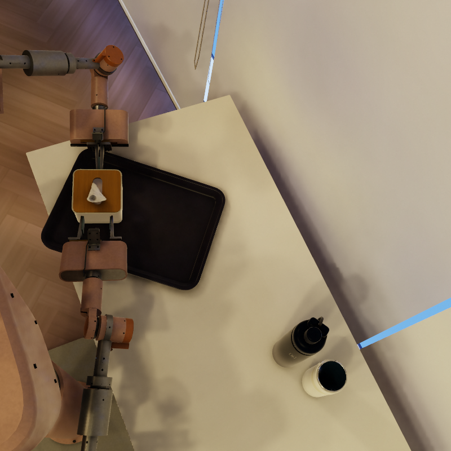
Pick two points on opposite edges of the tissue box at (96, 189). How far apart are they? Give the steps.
Real size ≈ 13.7 cm
Edge pixels: (96, 169), (96, 223)
Size in pixels = 223 - 169 = 54 px
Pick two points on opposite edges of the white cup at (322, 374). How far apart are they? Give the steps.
Real size ≈ 7.3 cm
Edge pixels: (317, 364), (332, 393)
Size in pixels = √((332 - 317)² + (393 - 364)²) = 33 px
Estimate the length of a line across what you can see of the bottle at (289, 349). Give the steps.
Real size ≈ 7.3 cm
Edge pixels: (282, 337), (298, 363)
Size in pixels = √((298 - 282)² + (363 - 337)²) = 31 px
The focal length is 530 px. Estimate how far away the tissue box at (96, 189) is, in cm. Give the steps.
Depth = focal length × real size / size in pixels = 530 × 13.7 / 54 = 134.5 cm
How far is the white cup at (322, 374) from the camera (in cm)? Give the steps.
Depth = focal length × real size / size in pixels = 530 × 7.3 / 33 = 117.2 cm
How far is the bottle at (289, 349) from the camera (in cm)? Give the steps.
Depth = focal length × real size / size in pixels = 530 × 7.3 / 31 = 124.8 cm
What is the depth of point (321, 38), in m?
1.184
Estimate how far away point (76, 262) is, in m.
1.191
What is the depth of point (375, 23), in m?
1.007
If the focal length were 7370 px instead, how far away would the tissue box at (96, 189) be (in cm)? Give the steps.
Depth = focal length × real size / size in pixels = 7370 × 13.7 / 54 = 1869.8 cm
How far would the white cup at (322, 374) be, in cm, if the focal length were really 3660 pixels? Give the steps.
Depth = focal length × real size / size in pixels = 3660 × 7.3 / 33 = 809.6 cm
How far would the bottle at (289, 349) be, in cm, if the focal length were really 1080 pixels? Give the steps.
Depth = focal length × real size / size in pixels = 1080 × 7.3 / 31 = 254.3 cm
